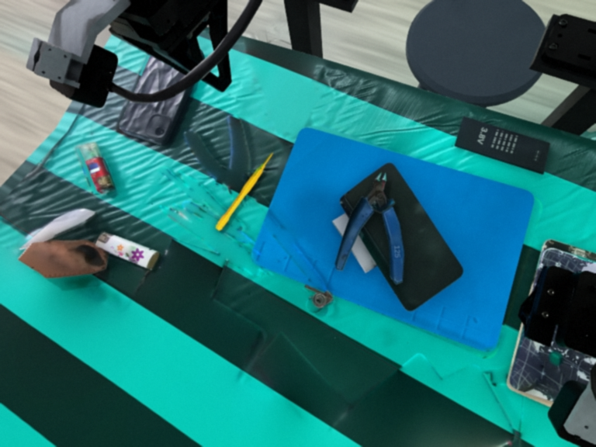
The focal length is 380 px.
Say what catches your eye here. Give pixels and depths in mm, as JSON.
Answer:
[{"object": "phone housing", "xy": [570, 248], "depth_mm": 418}, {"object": "white floral lighter", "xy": [137, 254], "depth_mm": 469}, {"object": "blue handled cutters", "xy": [355, 225], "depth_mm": 426}, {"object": "black phone battery", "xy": [529, 156], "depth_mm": 452}, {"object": "small brown metal fitting", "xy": [317, 299], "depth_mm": 430}]

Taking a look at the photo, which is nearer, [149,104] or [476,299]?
[476,299]

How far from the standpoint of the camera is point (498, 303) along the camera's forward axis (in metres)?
0.41

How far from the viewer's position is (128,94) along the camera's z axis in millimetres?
239

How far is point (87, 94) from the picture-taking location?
270 millimetres

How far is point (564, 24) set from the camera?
47.5cm

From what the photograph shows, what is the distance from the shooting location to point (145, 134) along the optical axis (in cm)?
50.9

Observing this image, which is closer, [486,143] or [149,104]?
[486,143]

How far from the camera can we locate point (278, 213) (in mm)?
468

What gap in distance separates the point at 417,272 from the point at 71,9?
374mm

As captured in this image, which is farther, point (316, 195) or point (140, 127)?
point (140, 127)

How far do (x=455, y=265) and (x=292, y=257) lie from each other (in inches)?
7.11

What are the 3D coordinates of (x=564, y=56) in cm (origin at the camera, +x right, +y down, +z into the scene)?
(32.7, -20.5, 46.5)

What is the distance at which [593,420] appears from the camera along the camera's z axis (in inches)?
11.15

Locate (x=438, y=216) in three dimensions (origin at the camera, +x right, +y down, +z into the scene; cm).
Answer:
(16.5, -0.9, 44.6)

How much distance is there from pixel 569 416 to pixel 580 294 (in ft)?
0.31

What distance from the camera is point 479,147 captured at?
462 millimetres

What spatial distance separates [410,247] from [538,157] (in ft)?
0.65
